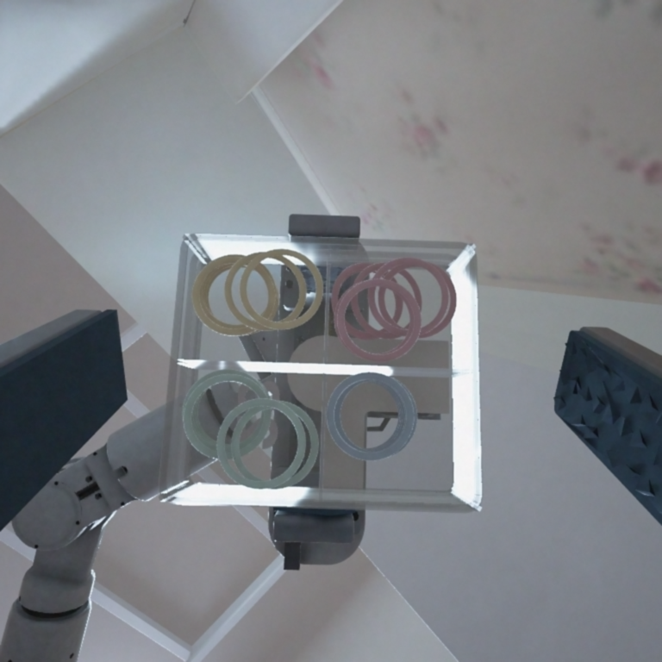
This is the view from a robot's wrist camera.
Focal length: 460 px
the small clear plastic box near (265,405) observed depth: 10.4 cm.
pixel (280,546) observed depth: 20.7 cm.
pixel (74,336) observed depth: 7.7 cm.
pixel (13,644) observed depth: 43.1 cm.
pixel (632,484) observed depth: 7.1 cm.
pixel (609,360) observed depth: 7.8 cm.
